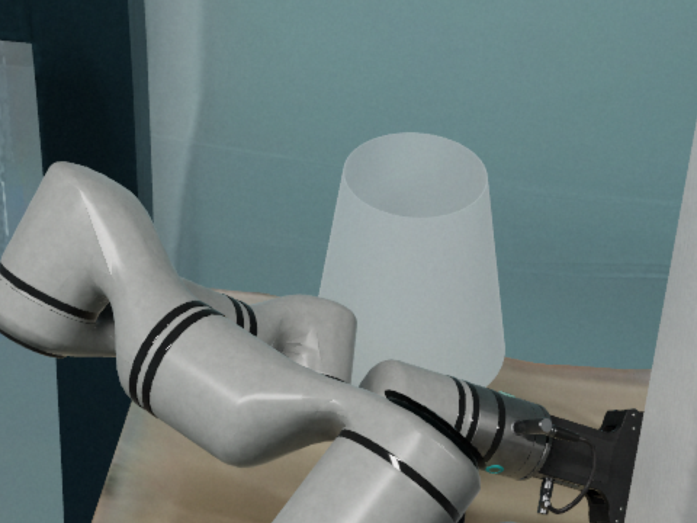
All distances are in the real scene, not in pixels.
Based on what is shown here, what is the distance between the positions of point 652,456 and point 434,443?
25.8 cm

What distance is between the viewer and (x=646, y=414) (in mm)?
843

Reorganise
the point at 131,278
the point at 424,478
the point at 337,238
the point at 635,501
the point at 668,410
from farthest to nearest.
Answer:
the point at 337,238 > the point at 131,278 > the point at 424,478 > the point at 635,501 > the point at 668,410

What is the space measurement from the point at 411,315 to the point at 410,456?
1.524 feet

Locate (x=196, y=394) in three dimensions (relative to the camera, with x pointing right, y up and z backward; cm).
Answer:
(-8.4, -7.4, -109.1)

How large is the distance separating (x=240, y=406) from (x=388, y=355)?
0.447 metres

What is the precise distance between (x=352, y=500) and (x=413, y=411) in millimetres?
60

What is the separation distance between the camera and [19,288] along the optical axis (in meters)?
1.153

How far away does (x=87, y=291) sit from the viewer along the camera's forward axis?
115.5cm

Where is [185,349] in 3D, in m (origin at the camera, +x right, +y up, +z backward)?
(-0.092, -0.049, -1.101)

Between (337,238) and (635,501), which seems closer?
(635,501)

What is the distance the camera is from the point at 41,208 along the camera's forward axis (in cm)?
115.5

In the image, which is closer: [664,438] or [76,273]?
[664,438]

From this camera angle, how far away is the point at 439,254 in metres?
1.476

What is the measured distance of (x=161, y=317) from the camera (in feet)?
3.659

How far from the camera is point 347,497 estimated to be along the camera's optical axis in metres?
1.034

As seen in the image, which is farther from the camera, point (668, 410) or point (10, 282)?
point (10, 282)

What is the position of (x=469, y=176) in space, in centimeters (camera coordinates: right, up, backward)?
(9.6, 6.7, -154.8)

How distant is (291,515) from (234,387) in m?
0.083

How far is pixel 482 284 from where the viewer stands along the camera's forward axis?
4.977ft

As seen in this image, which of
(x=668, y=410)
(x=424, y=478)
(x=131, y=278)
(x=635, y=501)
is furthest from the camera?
(x=131, y=278)

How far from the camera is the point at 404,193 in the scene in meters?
1.590

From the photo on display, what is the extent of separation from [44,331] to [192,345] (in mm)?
106
